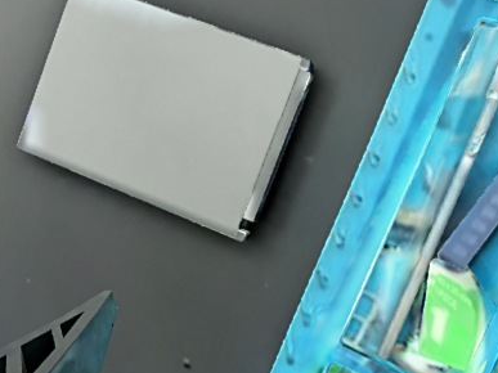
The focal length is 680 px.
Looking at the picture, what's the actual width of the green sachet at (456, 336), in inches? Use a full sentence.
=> The green sachet at (456, 336) is roughly 1 in across.
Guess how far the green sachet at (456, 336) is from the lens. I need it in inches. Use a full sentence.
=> Measured from the camera, the green sachet at (456, 336) is 9 in away.
